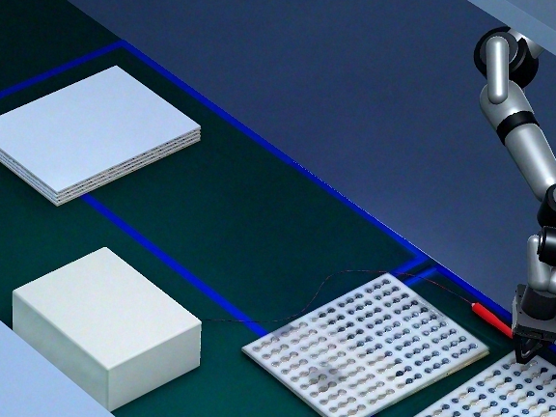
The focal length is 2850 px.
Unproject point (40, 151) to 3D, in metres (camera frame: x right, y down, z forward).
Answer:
(-0.401, -0.097, 4.794)

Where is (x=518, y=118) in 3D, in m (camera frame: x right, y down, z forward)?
(0.369, -0.138, 4.367)

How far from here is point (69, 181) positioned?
4.728 meters

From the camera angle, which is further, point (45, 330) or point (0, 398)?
point (45, 330)

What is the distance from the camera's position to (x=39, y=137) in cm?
482.5

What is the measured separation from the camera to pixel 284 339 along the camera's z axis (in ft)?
14.617

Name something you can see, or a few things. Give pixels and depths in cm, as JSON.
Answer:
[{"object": "red pen", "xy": [482, 310], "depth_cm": 453.0}, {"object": "white rectangular slab", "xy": [491, 381], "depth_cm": 437.5}]

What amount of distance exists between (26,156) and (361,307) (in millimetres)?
657

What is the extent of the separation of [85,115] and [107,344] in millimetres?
690

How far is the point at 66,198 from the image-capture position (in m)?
4.728

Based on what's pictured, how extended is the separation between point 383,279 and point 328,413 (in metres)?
0.344

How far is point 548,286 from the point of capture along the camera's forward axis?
14.045 feet

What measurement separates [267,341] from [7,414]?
6.369 ft

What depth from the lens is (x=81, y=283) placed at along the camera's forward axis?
14.489 feet

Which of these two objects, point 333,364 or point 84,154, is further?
point 84,154

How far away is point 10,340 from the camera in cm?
260.4

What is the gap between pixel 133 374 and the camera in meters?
4.305

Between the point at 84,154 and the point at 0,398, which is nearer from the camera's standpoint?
the point at 0,398
